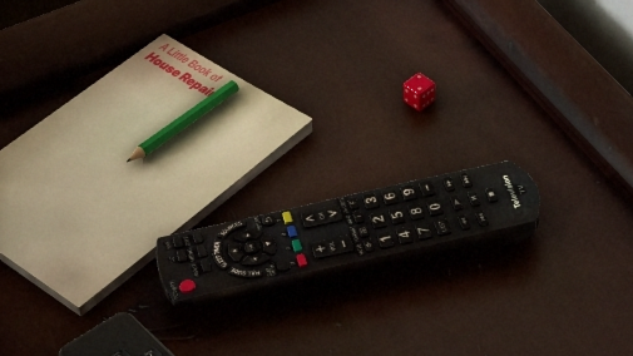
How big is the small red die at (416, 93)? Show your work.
Real size ~ 2.1 cm
Edges: (405, 102), (433, 81)
Size in pixels = sqrt((433 - 405)**2 + (102 - 81)**2) = 35 px
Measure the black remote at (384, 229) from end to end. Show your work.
Real size ~ 21.1 cm
Edges: (160, 279), (538, 195)
Size in pixels = sqrt((538 - 160)**2 + (279 - 195)**2) = 387 px
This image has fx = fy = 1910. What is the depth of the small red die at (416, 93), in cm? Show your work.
Depth = focal length * real size / size in pixels = 1910 * 2.1 / 35 = 114.6 cm
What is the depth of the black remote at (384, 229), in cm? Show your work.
Depth = focal length * real size / size in pixels = 1910 * 21.1 / 387 = 104.1 cm
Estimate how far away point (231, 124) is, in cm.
111.0
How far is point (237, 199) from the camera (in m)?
1.084
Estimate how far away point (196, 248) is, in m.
1.025
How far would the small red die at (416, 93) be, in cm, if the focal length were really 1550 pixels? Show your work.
Depth = focal length * real size / size in pixels = 1550 * 2.1 / 35 = 93.0 cm
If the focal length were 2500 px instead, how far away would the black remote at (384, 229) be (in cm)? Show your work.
Depth = focal length * real size / size in pixels = 2500 * 21.1 / 387 = 136.3 cm
